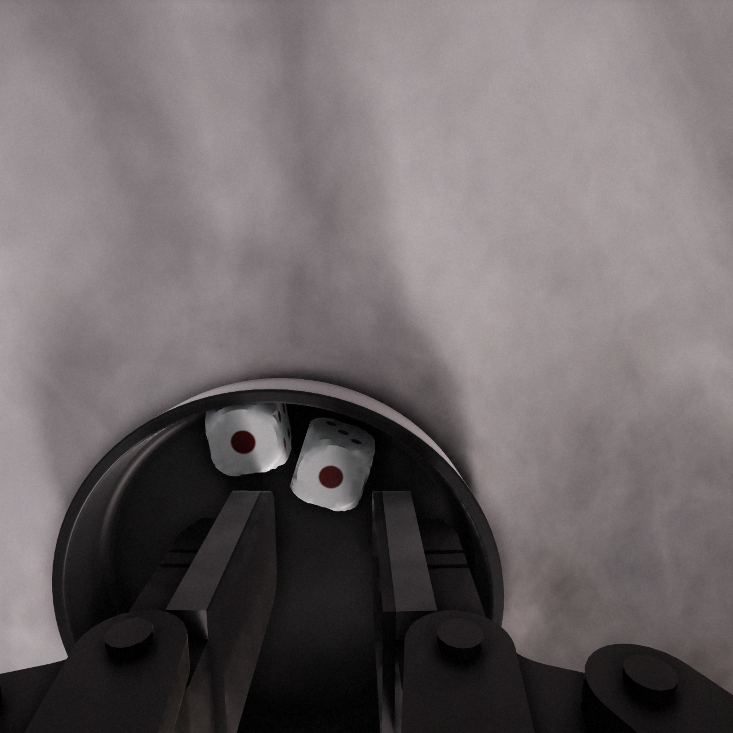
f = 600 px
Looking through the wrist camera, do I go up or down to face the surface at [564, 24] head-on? up
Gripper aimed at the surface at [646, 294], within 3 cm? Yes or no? No
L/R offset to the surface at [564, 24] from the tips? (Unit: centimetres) right 4.0
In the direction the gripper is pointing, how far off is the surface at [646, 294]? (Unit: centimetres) 1.5
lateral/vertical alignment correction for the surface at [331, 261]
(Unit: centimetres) right 0.2, then up 5.0
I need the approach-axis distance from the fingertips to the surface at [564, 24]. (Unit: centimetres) 1.3
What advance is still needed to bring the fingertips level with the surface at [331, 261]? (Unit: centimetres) 1.6
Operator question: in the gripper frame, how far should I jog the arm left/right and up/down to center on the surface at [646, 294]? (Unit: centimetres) right 5.8, then up 4.4
